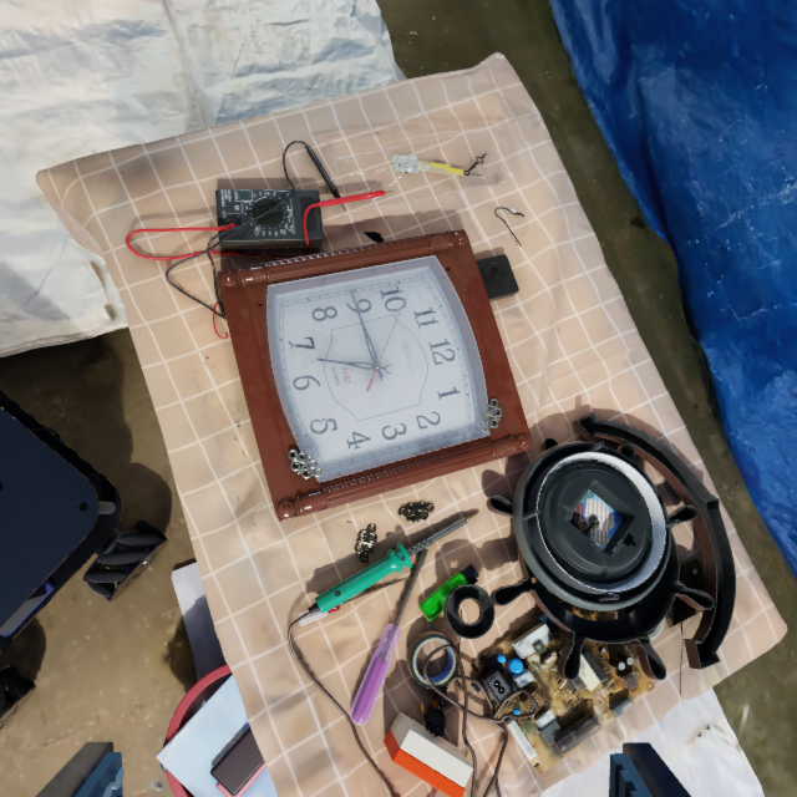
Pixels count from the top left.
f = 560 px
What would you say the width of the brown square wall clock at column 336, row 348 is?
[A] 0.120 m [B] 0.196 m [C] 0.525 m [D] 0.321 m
[D] 0.321 m
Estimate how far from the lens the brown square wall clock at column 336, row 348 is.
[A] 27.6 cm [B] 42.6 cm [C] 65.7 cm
[C] 65.7 cm
